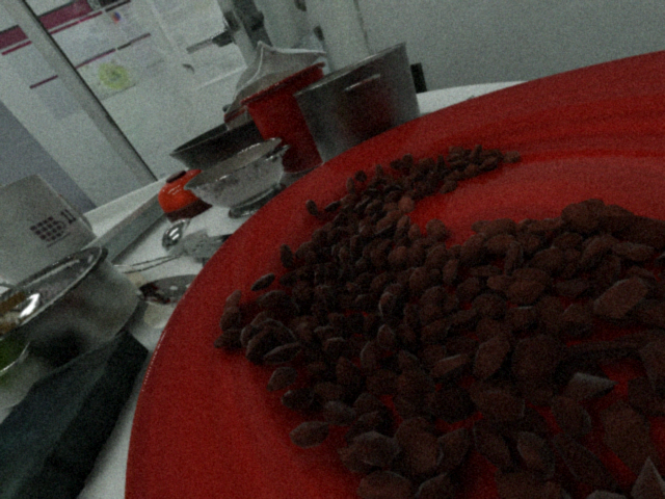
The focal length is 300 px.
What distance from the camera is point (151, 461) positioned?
7.0 cm

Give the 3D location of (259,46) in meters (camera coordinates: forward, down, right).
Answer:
(0.374, -0.249, -0.090)

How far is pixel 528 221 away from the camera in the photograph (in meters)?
0.101

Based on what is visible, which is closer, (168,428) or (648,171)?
(168,428)

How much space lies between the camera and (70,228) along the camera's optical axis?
0.290 m

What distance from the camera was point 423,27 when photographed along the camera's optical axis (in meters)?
0.538

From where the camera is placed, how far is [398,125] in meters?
0.221

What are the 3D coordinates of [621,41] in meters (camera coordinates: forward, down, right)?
(0.295, -0.202, 0.280)

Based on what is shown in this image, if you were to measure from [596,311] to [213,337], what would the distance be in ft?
0.365

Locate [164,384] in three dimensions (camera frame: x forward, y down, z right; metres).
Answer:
(0.090, 0.040, -0.050)

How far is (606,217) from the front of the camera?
0.295ft

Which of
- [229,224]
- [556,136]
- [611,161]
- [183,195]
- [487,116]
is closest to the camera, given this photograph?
[611,161]

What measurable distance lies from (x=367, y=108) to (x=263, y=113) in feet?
0.378

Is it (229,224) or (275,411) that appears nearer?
(275,411)

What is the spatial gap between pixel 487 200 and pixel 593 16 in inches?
13.08

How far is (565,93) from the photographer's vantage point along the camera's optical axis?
16.1cm

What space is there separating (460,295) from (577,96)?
0.459 ft

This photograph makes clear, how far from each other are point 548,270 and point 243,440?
3.66 inches

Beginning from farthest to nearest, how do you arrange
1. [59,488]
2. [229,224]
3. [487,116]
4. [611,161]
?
[229,224] → [487,116] → [611,161] → [59,488]

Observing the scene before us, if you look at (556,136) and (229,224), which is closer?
(556,136)

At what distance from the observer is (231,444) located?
7.1 centimetres

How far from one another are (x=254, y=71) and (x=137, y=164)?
1777mm

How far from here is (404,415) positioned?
0.075 m
